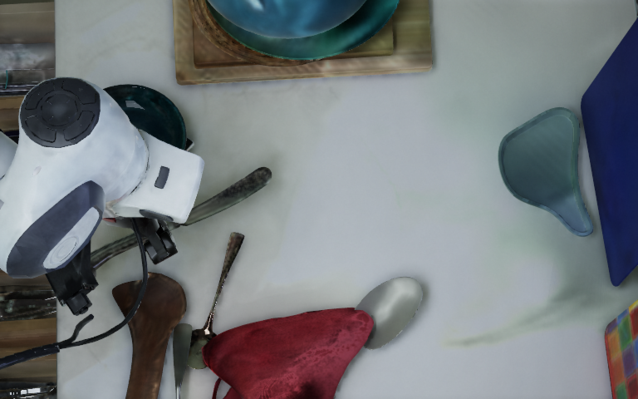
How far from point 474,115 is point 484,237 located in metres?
0.145

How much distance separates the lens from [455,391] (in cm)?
189.8

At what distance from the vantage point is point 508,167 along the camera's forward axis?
2.000 meters

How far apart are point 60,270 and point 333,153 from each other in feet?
1.303

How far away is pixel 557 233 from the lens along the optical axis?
197.3 centimetres

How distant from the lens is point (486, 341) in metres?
1.921

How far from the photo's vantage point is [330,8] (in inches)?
76.85

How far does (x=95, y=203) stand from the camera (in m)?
1.620

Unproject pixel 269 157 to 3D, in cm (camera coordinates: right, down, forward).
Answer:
(-5.3, -4.5, 200.6)

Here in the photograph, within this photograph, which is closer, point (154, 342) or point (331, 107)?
point (154, 342)

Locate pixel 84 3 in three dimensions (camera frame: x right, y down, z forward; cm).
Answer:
(-26.4, -22.0, 208.3)

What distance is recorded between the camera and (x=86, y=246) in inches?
68.37

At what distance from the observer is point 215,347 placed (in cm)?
189.3

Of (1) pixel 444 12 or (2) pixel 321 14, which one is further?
(1) pixel 444 12

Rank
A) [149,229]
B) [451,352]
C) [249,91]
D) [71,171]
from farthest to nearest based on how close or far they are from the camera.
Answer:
1. [249,91]
2. [451,352]
3. [149,229]
4. [71,171]

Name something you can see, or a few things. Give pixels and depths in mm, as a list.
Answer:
- long metal utensil (203, 210): 1926 mm
- small wooden board (218, 57): 2030 mm
- red cloth (292, 366): 1870 mm
- silver serving spoon (399, 302): 1920 mm

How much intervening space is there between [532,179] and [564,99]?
0.109 metres

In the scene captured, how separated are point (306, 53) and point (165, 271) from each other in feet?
0.926
